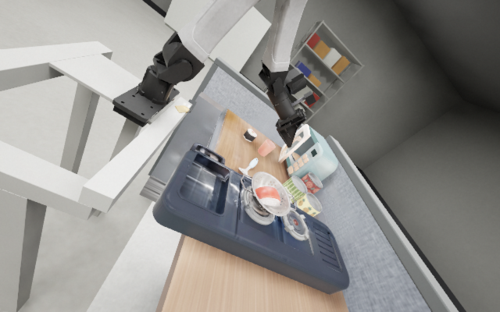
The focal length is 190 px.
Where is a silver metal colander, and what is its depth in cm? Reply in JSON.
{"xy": [281, 189], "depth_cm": 40.4}
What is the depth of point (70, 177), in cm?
28.3
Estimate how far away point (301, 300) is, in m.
0.348
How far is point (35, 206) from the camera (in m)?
0.301
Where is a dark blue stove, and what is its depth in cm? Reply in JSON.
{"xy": [220, 203], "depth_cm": 36.1}
